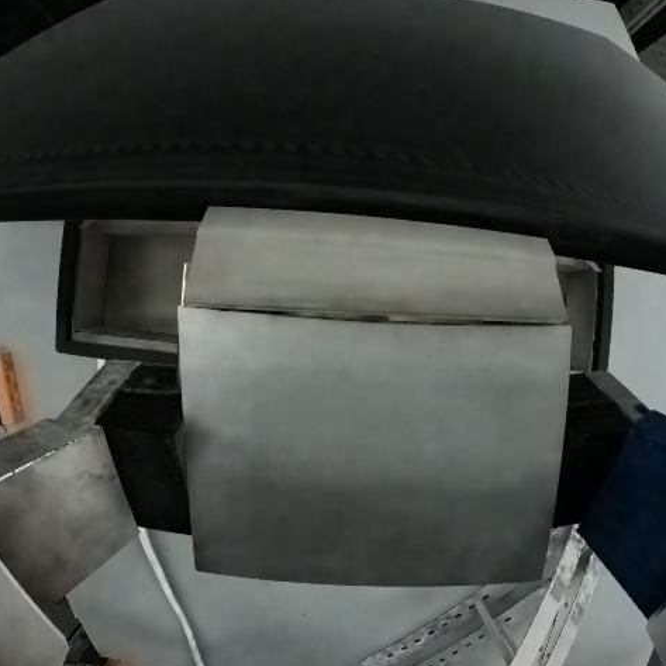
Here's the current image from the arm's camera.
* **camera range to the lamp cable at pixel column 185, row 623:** 285 mm
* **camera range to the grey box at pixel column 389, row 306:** 41 mm
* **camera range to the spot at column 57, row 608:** 1218 mm
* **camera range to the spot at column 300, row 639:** 293 mm
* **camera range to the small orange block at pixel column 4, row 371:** 261 mm
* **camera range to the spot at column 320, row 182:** 43 mm
